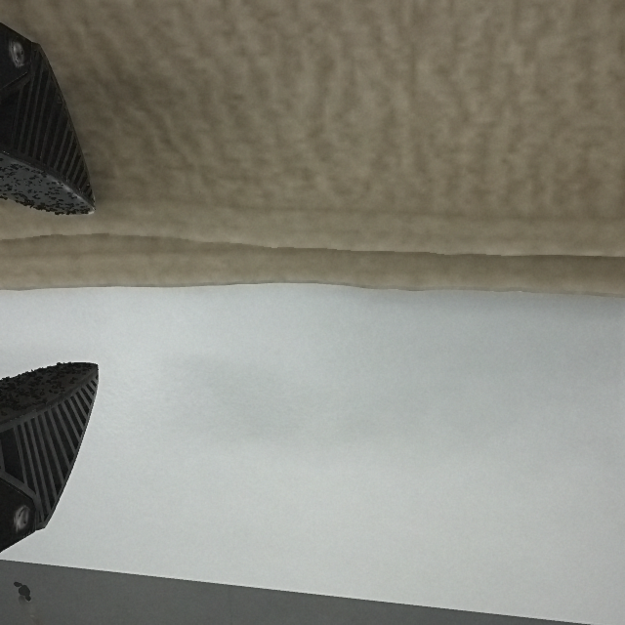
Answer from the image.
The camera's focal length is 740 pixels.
Question: Need depth of the point at (64, 221) from the camera. Report lengths in cm.
Answer: 20.4

Question: The point at (482, 64) to the point at (407, 270), how far (cm)?
Answer: 5.8

Question: Is it the case that the point at (486, 237) lies farther from the camera than the point at (17, 456)? Reply YES or NO.
Answer: YES

Question: Which one is deeper in the image, the point at (184, 203) or the point at (482, 64)?
Answer: point at (184, 203)

Question: distance from camera to the point at (407, 270) (cm)?
Answer: 20.3

Question: Distance of the point at (545, 88) from camera < 10 cm? Reply YES or NO.
Answer: NO

